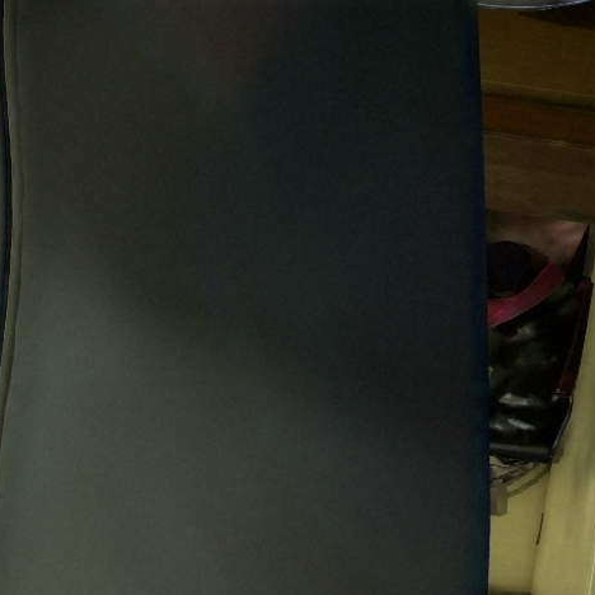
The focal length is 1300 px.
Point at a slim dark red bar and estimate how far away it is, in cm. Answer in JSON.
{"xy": [571, 352], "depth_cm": 77.7}
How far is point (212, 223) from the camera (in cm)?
13.2
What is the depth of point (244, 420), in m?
0.133
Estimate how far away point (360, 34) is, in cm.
13.8
